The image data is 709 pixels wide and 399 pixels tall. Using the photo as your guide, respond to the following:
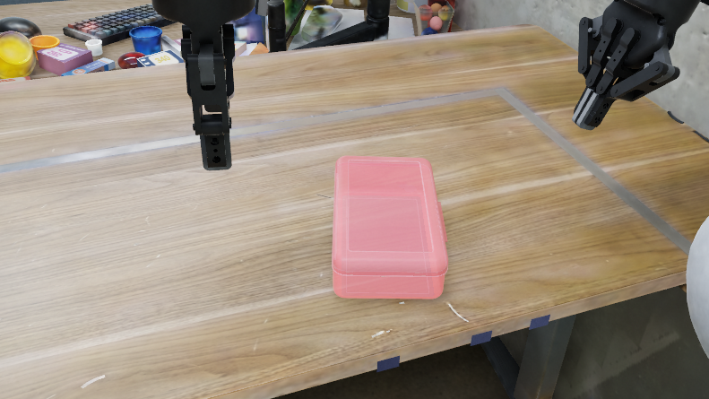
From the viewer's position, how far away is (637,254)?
80.8cm

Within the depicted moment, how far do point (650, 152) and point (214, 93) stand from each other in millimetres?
744

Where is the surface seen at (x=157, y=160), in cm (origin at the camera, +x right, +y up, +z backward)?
(-26.9, 5.4, -94.6)

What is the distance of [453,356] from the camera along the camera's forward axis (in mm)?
1814

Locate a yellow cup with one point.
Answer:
(1, 55)

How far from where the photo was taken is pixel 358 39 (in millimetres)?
1412

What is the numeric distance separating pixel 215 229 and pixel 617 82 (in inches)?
18.82

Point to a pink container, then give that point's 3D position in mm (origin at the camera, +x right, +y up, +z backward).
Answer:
[374,191], at (23, 9, -796)

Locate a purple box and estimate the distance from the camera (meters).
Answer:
[59, 65], 1.426 meters

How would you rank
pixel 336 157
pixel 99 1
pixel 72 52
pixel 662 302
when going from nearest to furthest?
pixel 336 157 → pixel 662 302 → pixel 72 52 → pixel 99 1

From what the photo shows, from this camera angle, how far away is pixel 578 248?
2.668 feet

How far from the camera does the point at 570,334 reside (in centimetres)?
146.5

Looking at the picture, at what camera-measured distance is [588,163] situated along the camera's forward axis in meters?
0.969

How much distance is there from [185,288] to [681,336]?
87.1 centimetres

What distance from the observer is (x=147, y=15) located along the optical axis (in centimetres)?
166.0

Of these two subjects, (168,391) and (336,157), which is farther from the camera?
(336,157)

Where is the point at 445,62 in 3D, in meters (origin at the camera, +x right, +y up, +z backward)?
(0.166, 0.248, -1.236)

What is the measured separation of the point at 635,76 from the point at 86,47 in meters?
1.297

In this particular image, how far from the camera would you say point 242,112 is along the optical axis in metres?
1.062

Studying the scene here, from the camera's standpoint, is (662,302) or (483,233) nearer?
(483,233)
